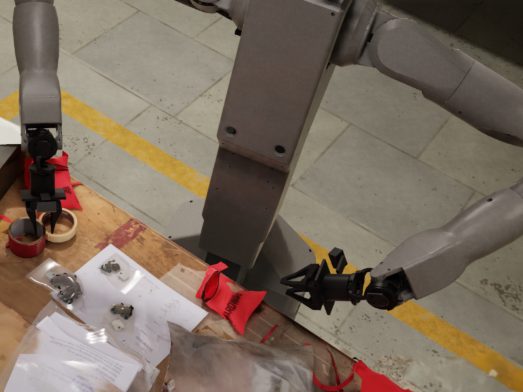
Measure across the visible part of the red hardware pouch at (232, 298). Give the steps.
True size: about 13.5 cm
Opposite edges: (203, 279), (252, 312)
Size in the image = sqrt((252 - 203)^2 + (312 - 279)^2) = 59 px
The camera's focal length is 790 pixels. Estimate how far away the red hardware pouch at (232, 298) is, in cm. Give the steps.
Distance = focal length * true size / size in the image = 790 * 13.5 / 59 = 180.8 cm
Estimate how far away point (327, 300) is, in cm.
166.9
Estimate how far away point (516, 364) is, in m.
2.812
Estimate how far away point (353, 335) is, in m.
2.814
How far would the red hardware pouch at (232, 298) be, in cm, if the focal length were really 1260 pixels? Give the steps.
Distance = focal length * true size / size in the image = 1260 * 13.5 / 59 = 288.3 cm
